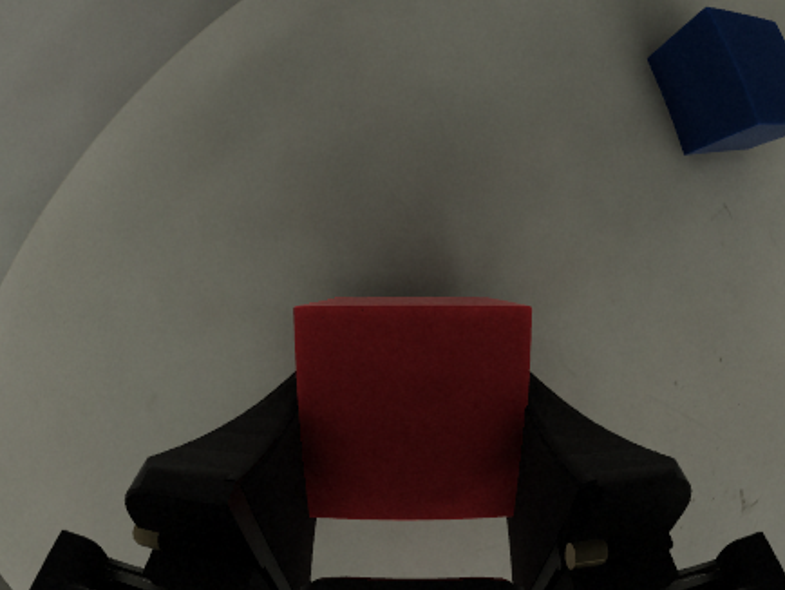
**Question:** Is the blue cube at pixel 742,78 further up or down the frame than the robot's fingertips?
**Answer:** Up.

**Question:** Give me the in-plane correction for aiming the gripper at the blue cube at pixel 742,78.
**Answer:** Right 4.7 inches; up 4.3 inches.

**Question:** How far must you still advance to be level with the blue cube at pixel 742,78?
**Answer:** About 1.0 inches.

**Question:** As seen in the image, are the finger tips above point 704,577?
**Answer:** Yes.

